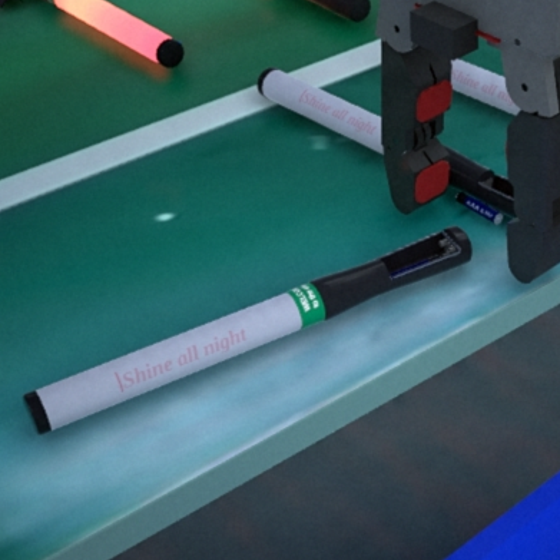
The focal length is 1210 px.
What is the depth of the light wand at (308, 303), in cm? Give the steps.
Real size ≈ 33.0 cm
Edge pixels: (27, 416), (469, 239)
Size in pixels = √((469 − 27)² + (416 − 239)²) = 476 px
Depth = focal length × real size / size in pixels = 1210 × 33.0 / 476 = 83.9 cm
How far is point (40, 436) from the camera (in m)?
0.770
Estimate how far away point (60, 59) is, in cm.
117.5
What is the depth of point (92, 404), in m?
0.770
